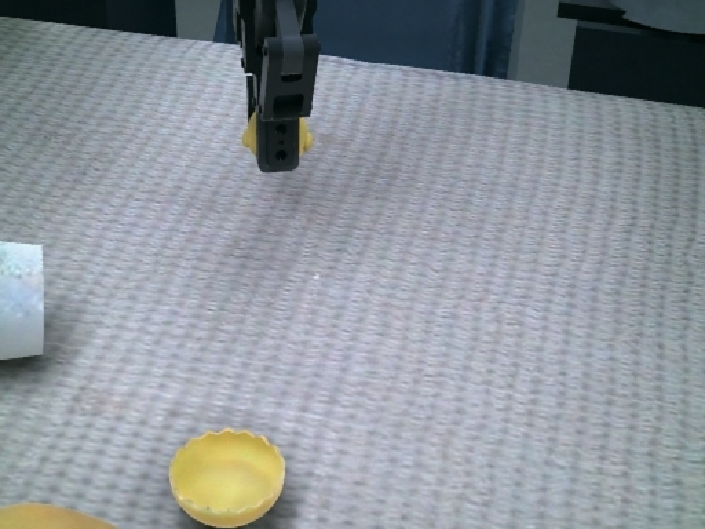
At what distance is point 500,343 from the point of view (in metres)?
0.667

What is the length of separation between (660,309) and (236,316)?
21.7 cm

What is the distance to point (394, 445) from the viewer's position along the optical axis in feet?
1.988

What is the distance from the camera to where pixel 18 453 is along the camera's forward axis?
59.5 cm

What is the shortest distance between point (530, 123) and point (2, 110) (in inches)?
12.86

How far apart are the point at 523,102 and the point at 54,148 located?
0.294 metres

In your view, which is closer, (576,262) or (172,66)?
(576,262)

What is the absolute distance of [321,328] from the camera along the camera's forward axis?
671mm

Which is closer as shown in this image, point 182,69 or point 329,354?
point 329,354

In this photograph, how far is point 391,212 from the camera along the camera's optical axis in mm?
756

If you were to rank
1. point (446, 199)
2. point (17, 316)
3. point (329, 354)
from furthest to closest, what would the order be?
1. point (446, 199)
2. point (329, 354)
3. point (17, 316)

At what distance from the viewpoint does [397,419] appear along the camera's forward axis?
62.0cm

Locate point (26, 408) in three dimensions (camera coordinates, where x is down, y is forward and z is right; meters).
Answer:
(0.066, 0.618, -0.149)

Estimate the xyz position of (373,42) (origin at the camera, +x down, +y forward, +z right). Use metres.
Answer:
(-0.173, 1.054, 0.017)

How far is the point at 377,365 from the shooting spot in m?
0.650

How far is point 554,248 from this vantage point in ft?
2.407

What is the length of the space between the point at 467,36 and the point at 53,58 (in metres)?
0.326
